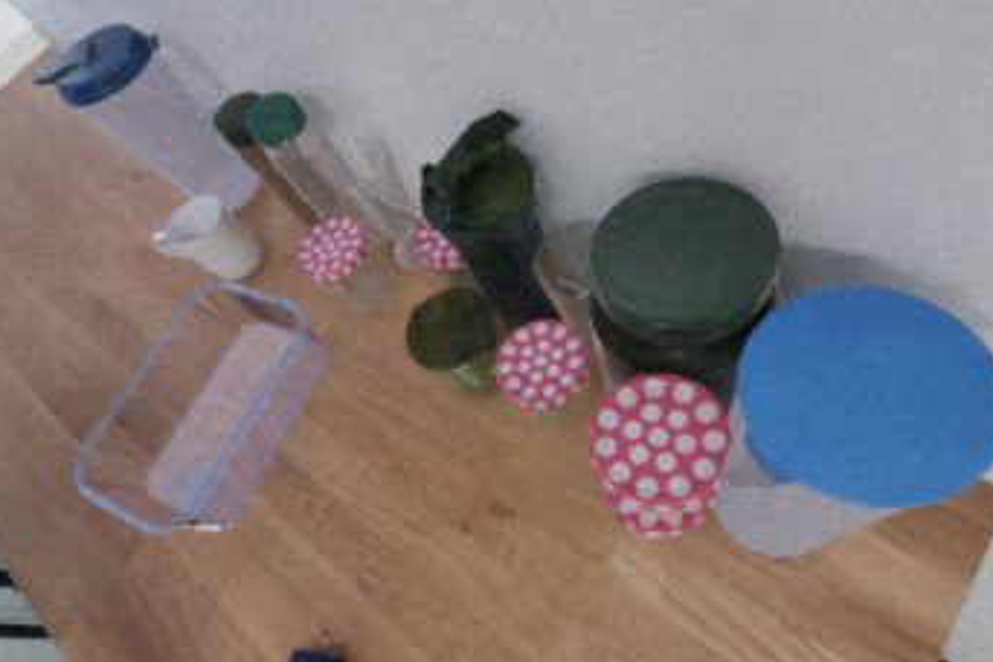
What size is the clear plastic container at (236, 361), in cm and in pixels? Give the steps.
Real span ~ 27.6 cm
Edge pixels: (133, 526), (272, 296)
Span in pixels = sqrt((272 - 133)**2 + (526 - 296)**2) = 269 px
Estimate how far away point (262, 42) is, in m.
0.550
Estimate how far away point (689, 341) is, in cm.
29.9
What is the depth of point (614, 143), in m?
0.364
